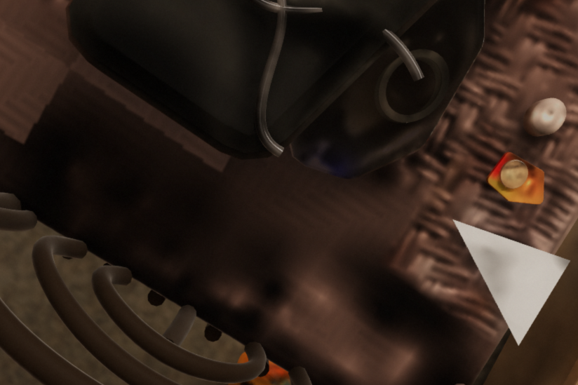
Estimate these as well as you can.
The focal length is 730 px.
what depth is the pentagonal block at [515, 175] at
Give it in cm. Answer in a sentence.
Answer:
It's 50.8 cm away.
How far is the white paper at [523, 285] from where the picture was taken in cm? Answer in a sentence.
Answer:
The depth is 52.2 cm.
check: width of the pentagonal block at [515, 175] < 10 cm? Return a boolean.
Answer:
true
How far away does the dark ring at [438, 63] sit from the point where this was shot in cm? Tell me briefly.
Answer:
Depth: 46.7 cm.
